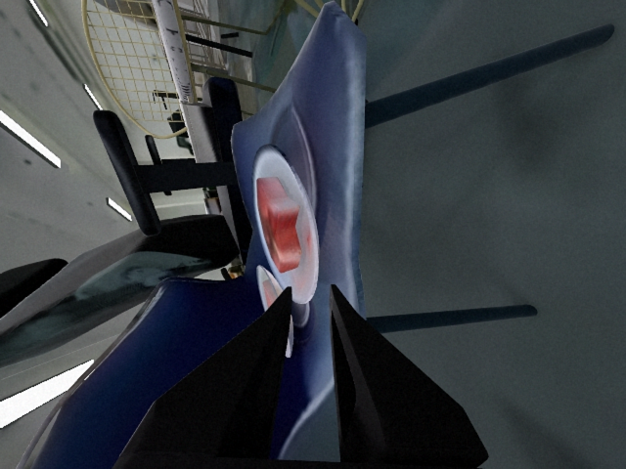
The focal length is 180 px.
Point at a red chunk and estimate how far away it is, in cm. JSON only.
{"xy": [270, 211], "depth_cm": 15.7}
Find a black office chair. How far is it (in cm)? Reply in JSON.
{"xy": [51, 319], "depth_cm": 37.0}
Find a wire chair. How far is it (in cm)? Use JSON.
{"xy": [82, 5], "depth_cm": 65.7}
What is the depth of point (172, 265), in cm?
46.8
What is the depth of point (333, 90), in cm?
11.9
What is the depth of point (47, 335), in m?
0.379
